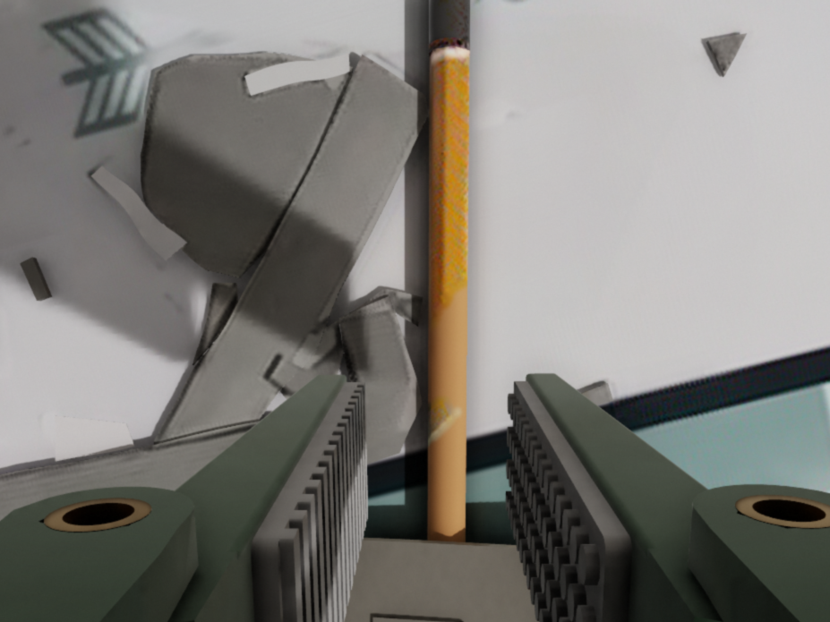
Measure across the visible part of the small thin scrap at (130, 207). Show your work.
True size ≈ 2.2 cm
Opposite edges: (94, 172), (176, 251)
Size in the image = √((176 − 94)² + (251 − 172)²) = 114 px
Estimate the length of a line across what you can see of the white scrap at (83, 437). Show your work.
True size ≈ 1.6 cm
Opposite edges: (55, 438), (131, 436)
Size in the image = √((131 − 55)² + (438 − 436)²) = 76 px
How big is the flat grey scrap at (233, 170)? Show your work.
True size ≈ 4.3 cm
Opposite edges: (213, 272), (257, 53)
Size in the image = √((257 − 213)² + (272 − 53)²) = 223 px
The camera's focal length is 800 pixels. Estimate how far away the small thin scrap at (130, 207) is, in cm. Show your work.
Depth = focal length × true size ÷ size in the image = 800 × 2.2 ÷ 114 = 15.4 cm
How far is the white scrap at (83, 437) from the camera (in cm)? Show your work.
Depth = focal length × true size ÷ size in the image = 800 × 1.6 ÷ 76 = 16.8 cm
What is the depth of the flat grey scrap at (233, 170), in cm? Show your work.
Depth = focal length × true size ÷ size in the image = 800 × 4.3 ÷ 223 = 15.4 cm
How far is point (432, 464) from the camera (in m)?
0.160
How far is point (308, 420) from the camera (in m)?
0.093
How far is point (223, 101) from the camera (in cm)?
15.8
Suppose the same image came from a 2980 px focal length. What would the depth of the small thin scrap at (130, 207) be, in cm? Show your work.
Depth = focal length × true size ÷ size in the image = 2980 × 2.2 ÷ 114 = 57.5 cm
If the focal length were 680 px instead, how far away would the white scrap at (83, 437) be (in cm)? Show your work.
Depth = focal length × true size ÷ size in the image = 680 × 1.6 ÷ 76 = 14.3 cm
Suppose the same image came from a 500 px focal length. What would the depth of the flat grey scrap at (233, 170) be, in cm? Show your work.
Depth = focal length × true size ÷ size in the image = 500 × 4.3 ÷ 223 = 9.6 cm
